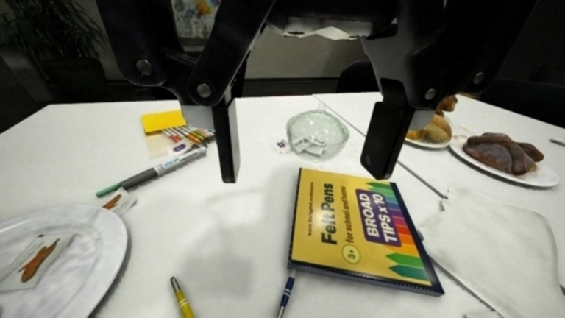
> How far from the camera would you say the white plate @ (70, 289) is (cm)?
18
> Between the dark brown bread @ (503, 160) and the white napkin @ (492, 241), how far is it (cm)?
24
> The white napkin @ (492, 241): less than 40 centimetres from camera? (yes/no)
Yes.
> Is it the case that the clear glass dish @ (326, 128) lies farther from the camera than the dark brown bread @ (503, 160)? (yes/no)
No.
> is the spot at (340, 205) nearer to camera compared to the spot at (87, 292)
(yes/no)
No.
